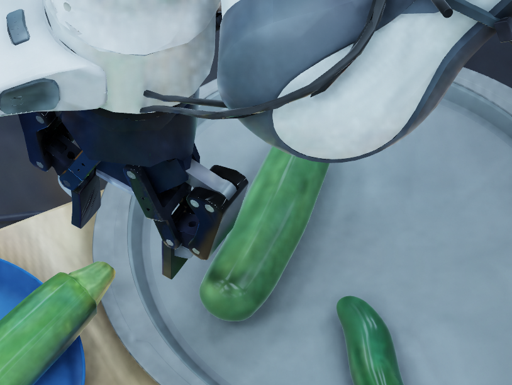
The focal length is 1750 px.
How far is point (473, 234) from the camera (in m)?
1.17
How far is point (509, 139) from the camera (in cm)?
121.8
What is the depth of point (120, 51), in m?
0.85
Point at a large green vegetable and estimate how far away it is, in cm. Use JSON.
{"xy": [272, 196], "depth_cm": 111.9}
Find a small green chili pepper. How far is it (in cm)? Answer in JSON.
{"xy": [376, 370], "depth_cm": 106.5}
